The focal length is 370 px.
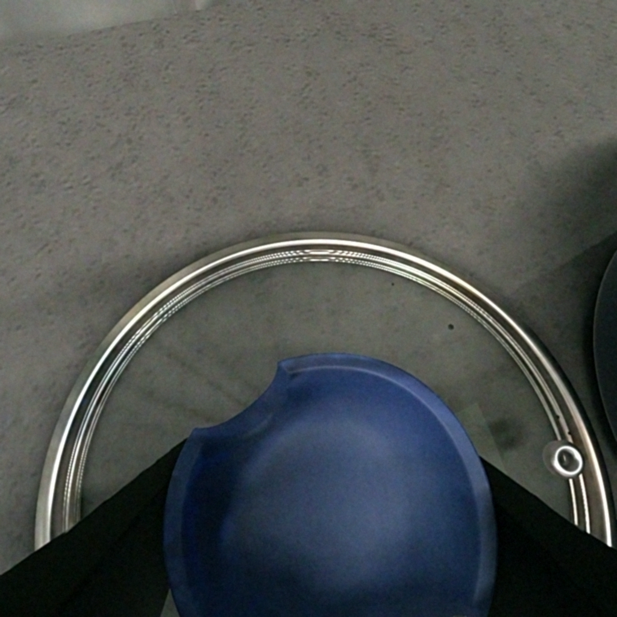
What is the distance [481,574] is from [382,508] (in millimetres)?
20

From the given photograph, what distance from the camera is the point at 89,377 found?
4.78 inches

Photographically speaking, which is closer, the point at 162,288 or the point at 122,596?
the point at 122,596

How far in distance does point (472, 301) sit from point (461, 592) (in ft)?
0.296

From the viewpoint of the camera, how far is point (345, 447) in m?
0.082

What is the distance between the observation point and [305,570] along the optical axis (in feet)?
0.245

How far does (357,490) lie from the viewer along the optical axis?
0.079 m

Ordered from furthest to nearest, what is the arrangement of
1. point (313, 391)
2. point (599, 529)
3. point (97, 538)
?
point (599, 529)
point (313, 391)
point (97, 538)

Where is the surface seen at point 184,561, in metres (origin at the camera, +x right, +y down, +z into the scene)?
(-0.022, 0.046, 0.068)

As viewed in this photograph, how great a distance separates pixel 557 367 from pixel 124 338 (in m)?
0.144

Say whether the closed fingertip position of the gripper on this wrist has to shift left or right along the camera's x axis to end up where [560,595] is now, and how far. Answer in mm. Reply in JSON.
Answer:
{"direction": "right", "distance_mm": 34}

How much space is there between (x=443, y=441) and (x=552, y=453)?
0.047 m

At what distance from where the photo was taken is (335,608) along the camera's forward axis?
7.2 cm

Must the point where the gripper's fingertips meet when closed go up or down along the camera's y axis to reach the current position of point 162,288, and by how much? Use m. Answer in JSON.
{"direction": "up", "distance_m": 0.044}

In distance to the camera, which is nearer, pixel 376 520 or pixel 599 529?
pixel 376 520

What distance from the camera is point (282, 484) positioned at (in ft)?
0.261

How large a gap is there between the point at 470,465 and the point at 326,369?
1.30 inches

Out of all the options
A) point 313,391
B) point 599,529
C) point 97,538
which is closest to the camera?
point 97,538

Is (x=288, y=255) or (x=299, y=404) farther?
(x=288, y=255)

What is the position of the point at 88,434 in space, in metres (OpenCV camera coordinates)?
(-0.072, 0.041, 0.122)

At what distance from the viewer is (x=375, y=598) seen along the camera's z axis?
0.072 m

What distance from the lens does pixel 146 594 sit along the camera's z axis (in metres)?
0.069

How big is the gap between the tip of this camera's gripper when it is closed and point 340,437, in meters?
0.021

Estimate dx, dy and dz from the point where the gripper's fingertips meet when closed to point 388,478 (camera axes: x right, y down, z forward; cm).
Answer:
(1.4, -0.1, -2.1)

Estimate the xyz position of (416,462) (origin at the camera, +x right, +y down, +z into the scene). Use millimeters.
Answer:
(23, 32, 78)

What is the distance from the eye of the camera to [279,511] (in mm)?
78
